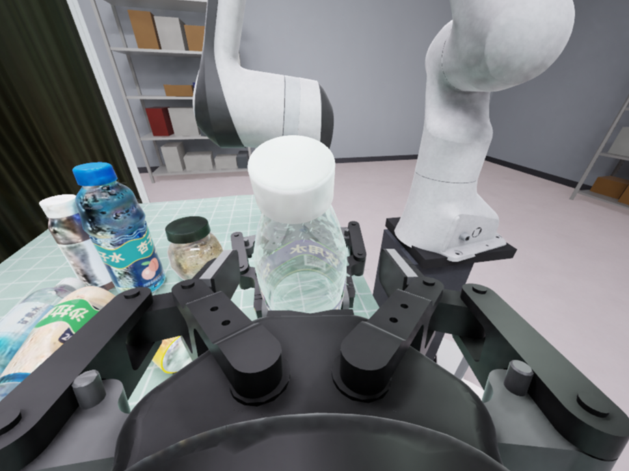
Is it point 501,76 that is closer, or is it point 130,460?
point 130,460

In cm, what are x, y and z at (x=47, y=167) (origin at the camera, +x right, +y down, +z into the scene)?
(-80.9, -21.0, 76.4)

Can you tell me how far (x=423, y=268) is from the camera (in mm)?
463

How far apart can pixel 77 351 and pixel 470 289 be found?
13.3 centimetres

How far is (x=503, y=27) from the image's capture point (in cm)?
26.2

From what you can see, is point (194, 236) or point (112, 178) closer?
point (112, 178)

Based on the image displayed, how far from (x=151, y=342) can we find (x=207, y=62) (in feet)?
1.007

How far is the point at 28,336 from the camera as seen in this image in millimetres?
273

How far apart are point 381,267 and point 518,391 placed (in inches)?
3.42

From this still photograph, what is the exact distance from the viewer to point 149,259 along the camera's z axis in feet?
1.258

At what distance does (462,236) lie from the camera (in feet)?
1.505

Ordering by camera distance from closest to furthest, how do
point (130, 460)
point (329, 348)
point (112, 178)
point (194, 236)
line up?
1. point (130, 460)
2. point (329, 348)
3. point (112, 178)
4. point (194, 236)

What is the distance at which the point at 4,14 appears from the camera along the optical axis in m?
0.625

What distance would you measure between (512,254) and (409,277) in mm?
521

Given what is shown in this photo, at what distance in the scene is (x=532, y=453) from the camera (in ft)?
0.179

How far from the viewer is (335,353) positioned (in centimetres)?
7.0

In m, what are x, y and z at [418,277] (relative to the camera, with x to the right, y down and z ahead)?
(0.047, 0.019, 0.109)

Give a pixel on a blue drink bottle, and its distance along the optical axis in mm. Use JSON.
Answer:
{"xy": [133, 252], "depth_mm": 360}
